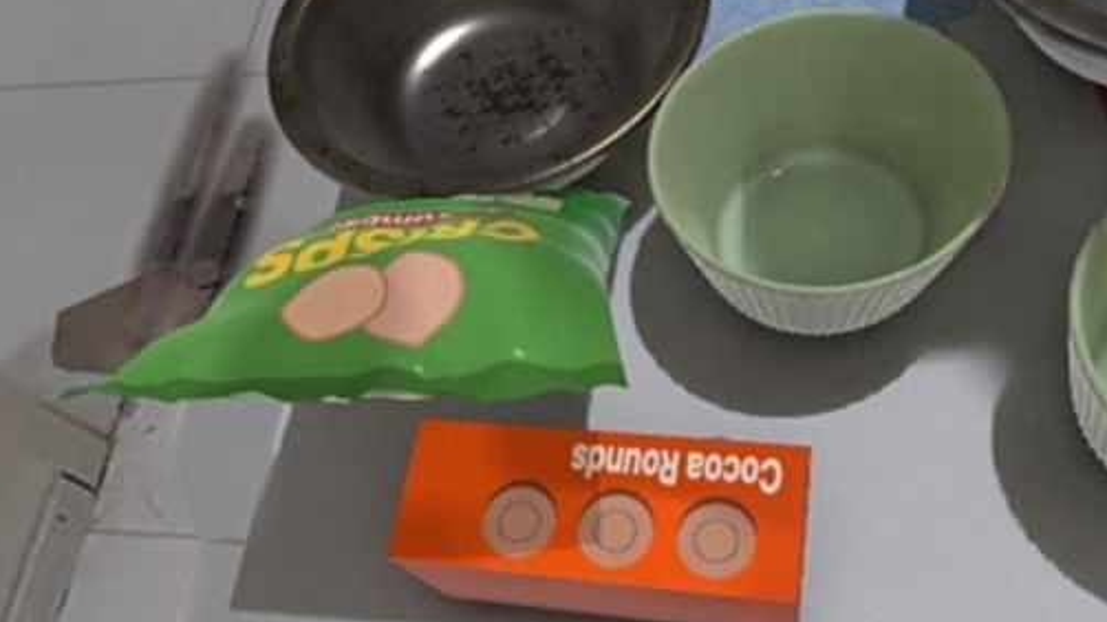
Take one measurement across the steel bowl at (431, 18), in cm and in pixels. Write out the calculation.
Actual span ≈ 18.5 cm
Edge pixels: (271, 39), (709, 14)
Apparent span = √((709 - 271)² + (39 - 14)²) = 439 px
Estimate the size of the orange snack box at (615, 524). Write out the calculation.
Actual span ≈ 12.5 cm
Edge pixels: (399, 505), (804, 542)
Apparent span = √((804 - 399)² + (542 - 505)²) = 407 px
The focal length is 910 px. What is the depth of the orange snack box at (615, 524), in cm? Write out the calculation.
Depth = focal length × actual span / apparent span = 910 × 12.5 / 407 = 27.9 cm
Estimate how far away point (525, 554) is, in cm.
27.3
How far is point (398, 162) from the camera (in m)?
0.41
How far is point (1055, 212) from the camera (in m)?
0.35
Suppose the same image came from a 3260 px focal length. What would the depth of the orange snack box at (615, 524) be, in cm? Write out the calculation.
Depth = focal length × actual span / apparent span = 3260 × 12.5 / 407 = 100.1 cm
